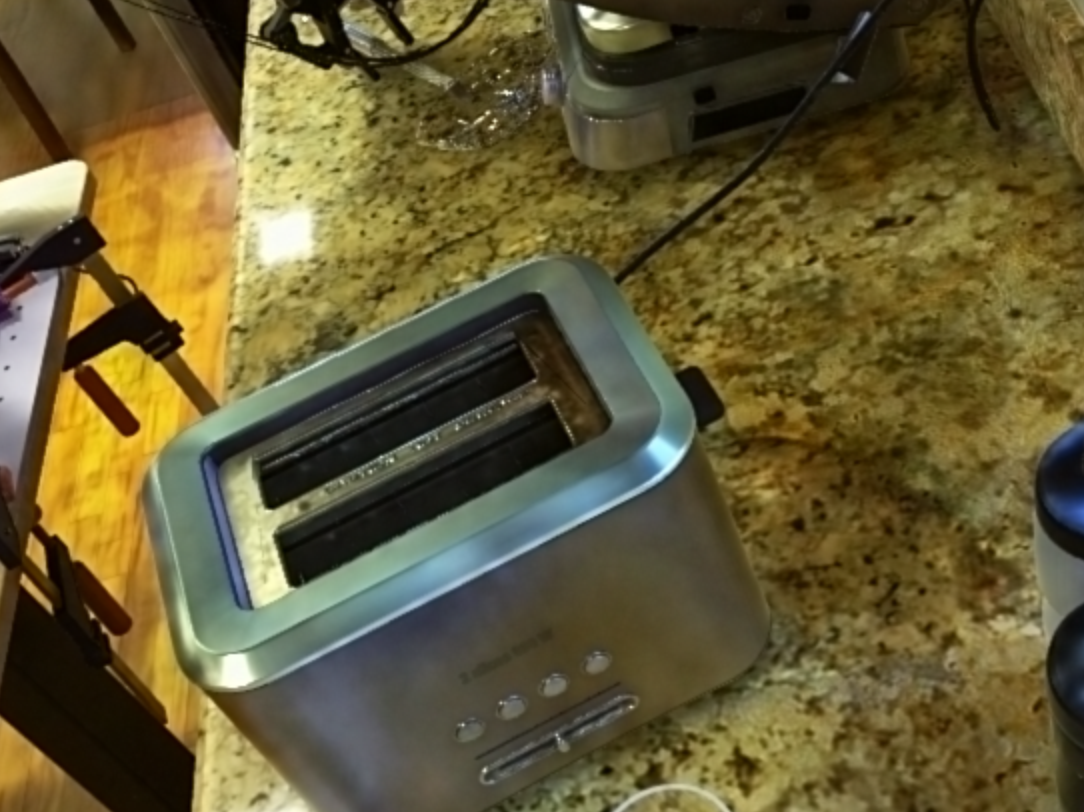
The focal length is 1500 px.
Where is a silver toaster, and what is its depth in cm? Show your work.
Location: (353, 589)
Opposite edges: (202, 688), (701, 439)
Apparent size = sqrt((701 - 202)^2 + (688 - 439)^2) = 558 px
True size ≈ 24.7 cm
Distance from the camera = focal length * true size / apparent size = 1500 * 24.7 / 558 = 66.4 cm
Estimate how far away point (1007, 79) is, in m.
1.12
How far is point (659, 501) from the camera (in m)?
0.70
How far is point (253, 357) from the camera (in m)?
1.11
